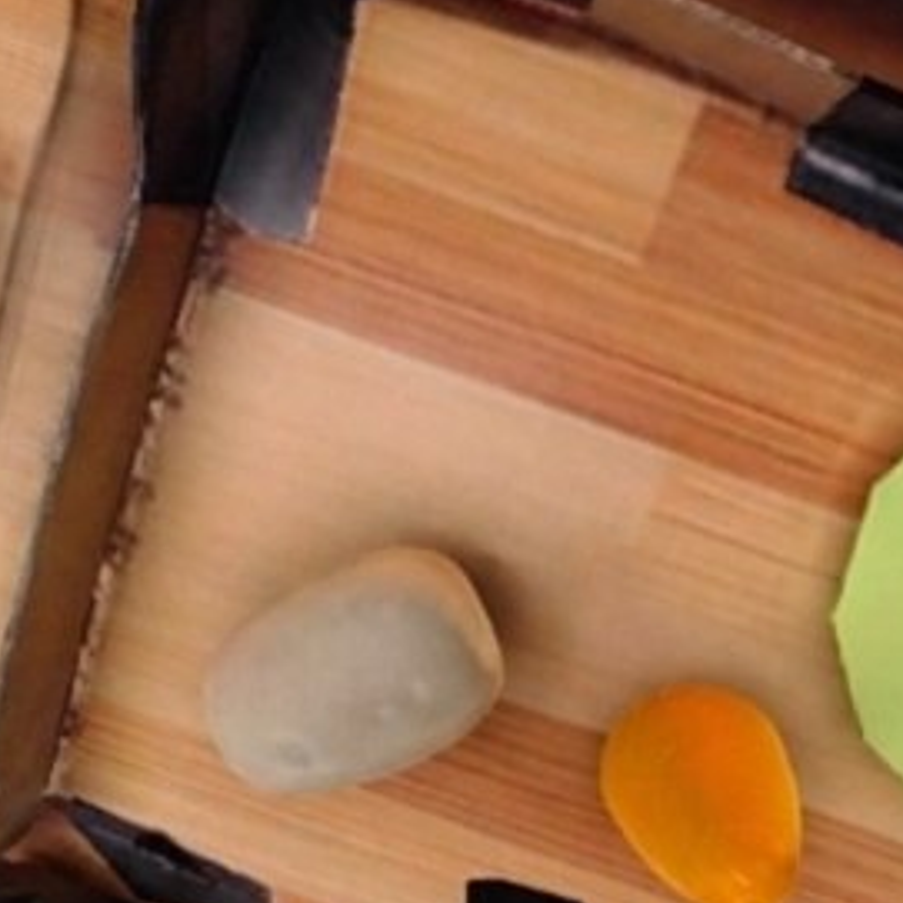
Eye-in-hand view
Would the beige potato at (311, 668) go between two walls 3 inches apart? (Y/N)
Y.
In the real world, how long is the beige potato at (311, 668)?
2.0 inches.
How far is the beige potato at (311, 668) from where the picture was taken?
6.0 inches.
